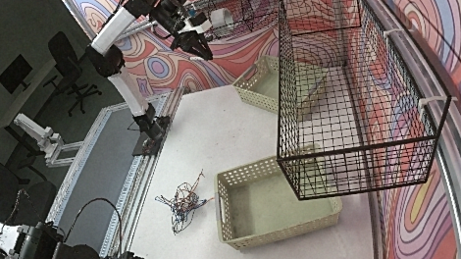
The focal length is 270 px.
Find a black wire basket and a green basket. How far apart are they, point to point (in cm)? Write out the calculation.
Black wire basket: at (384, 144), depth ≈ 19.2 cm
Green basket: at (264, 201), depth ≈ 71.3 cm
Difference in the image plane ≈ 14.1 cm
Depth difference = 71.3 - 19.2 = 52.1 cm
Total distance = √(difference in the image plane² + depth difference²) = √(14.1² + 52.1²) = 54.0 cm
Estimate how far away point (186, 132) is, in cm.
101.3
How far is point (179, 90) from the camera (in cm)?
123.5
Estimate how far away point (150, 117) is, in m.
0.948
